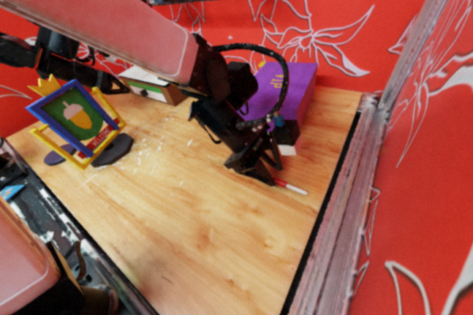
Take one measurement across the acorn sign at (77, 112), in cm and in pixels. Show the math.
True span ≈ 9.0 cm
Edges: (62, 126), (89, 102)
Span in pixels = √((89 - 62)² + (126 - 102)²) = 36 px
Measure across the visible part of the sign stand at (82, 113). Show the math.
True span ≈ 19.2 cm
Edges: (55, 151), (100, 90)
Span in pixels = √((100 - 55)² + (151 - 90)²) = 76 px
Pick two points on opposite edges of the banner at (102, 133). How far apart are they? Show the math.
True span ≈ 9.1 cm
Edges: (88, 148), (111, 125)
Span in pixels = √((111 - 88)² + (148 - 125)²) = 33 px
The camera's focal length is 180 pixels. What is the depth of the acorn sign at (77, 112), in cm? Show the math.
Distance = focal length × true span / span in pixels = 180 × 9.0 / 36 = 45.0 cm
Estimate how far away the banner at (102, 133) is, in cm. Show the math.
Distance = focal length × true span / span in pixels = 180 × 9.1 / 33 = 49.6 cm
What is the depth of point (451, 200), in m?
0.141
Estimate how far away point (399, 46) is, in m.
0.470
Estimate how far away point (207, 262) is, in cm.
29.7
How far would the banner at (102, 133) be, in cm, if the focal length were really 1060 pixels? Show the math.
Distance = focal length × true span / span in pixels = 1060 × 9.1 / 33 = 292.3 cm
